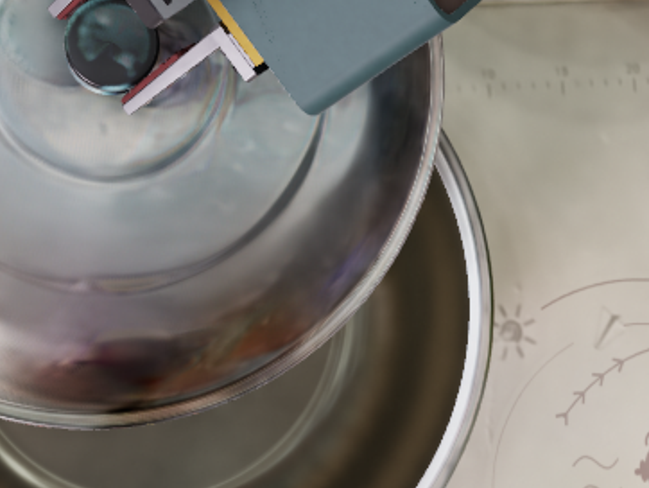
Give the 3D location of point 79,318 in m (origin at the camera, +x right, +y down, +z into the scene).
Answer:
(-0.109, 0.033, 0.556)

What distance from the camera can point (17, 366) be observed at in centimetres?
56.1

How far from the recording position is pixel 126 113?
21.71 inches

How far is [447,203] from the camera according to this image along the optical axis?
669 millimetres

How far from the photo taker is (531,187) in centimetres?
77.7

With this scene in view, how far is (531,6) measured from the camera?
0.78 metres

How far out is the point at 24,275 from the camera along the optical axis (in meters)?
0.55

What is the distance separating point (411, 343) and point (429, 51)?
18.1 cm

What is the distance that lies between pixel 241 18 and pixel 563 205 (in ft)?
1.18

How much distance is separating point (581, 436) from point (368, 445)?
14.9 cm

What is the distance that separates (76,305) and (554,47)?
0.38 meters

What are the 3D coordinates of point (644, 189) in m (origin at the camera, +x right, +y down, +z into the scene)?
(0.204, -0.035, 0.793)

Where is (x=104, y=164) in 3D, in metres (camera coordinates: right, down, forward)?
(-0.097, -0.035, 0.550)

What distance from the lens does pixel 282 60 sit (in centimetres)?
47.8

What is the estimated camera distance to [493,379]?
2.511 ft

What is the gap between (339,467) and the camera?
0.72 metres
